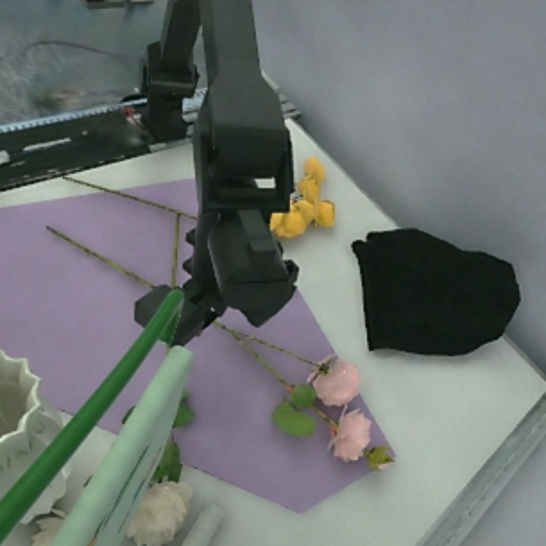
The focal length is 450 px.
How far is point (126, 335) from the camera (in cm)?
58.6
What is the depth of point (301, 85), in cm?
95.9
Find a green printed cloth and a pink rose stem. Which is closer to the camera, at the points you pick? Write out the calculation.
Green printed cloth: at (126, 473), depth ≈ 20.2 cm
Pink rose stem: at (353, 430), depth ≈ 55.4 cm
Comparison: 20.2 < 55.4
Closer: green printed cloth
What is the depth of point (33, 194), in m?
0.67
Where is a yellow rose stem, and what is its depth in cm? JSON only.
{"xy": [290, 222], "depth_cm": 72.4}
